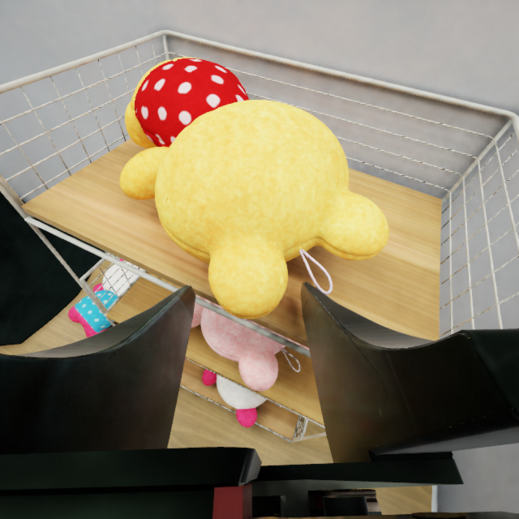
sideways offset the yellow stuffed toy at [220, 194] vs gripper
9 millimeters to the left.
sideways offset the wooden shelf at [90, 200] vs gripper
116 millimeters to the left.
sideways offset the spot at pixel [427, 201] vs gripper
161 millimeters to the right.
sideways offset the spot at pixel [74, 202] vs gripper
126 millimeters to the left.
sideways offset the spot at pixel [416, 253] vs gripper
126 millimeters to the right.
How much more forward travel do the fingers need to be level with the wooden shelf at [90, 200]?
~80 millimeters.
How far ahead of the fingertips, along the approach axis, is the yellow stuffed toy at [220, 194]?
~10 millimeters.
